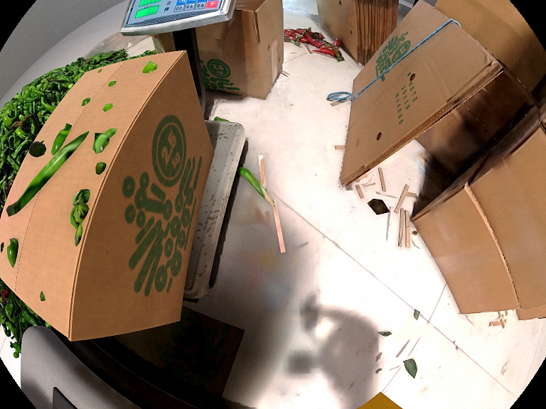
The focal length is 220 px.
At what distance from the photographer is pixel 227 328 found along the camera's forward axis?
34.3 cm

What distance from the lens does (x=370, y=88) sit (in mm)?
475

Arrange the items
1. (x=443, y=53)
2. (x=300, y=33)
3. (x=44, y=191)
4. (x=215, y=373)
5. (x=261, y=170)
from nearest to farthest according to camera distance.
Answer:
(x=44, y=191), (x=443, y=53), (x=215, y=373), (x=261, y=170), (x=300, y=33)

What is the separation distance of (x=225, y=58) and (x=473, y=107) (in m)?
0.653

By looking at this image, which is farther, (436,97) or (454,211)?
(454,211)

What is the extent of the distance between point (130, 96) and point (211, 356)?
16.38 inches

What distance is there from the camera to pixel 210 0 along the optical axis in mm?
233

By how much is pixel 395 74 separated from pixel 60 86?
1.042 m

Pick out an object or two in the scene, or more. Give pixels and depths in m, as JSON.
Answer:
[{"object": "dark brown scrap", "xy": [377, 203], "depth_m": 0.458}, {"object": "green pepper", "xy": [244, 173], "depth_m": 0.456}, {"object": "digital scale", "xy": [221, 184], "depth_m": 0.354}]

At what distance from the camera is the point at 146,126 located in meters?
0.157

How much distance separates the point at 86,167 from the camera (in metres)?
0.120

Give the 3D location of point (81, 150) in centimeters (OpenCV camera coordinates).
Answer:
(-16.2, -4.6, 12.7)

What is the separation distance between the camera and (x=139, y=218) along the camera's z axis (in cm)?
16.7

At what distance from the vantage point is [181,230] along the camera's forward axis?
10.54 inches

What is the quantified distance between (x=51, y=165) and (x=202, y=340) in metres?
0.363

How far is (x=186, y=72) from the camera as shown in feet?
0.674

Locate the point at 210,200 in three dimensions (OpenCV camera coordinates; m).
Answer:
(-0.103, -0.006, 0.342)

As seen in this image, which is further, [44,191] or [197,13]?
[197,13]
